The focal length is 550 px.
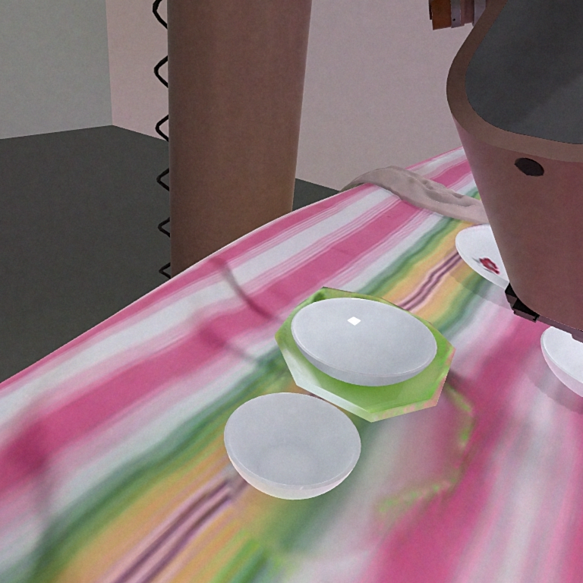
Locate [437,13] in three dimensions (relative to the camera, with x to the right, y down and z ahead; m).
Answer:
(0.217, -0.413, 0.813)

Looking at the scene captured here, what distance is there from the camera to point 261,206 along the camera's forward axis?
72.0 centimetres

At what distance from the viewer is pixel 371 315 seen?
0.327 m

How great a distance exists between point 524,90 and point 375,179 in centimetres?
54.4

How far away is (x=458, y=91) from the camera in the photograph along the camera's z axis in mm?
107

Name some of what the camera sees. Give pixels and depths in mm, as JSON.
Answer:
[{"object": "crumpled cloth", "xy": [445, 203], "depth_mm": 553}, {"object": "white dish", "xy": [295, 427], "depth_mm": 248}]

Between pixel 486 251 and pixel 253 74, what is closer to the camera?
pixel 486 251

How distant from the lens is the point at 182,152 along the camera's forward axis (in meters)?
0.699

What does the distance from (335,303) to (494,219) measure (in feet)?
0.657

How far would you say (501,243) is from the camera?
0.138 m

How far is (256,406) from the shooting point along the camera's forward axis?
24.4cm

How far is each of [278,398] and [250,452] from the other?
28mm

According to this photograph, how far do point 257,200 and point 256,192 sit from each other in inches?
0.42

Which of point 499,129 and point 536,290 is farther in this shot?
point 536,290

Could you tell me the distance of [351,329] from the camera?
32.3 cm

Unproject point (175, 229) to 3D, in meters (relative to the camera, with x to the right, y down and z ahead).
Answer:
(-0.161, -0.086, 0.762)

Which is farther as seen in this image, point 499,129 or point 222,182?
point 222,182

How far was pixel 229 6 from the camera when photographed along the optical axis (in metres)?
0.601
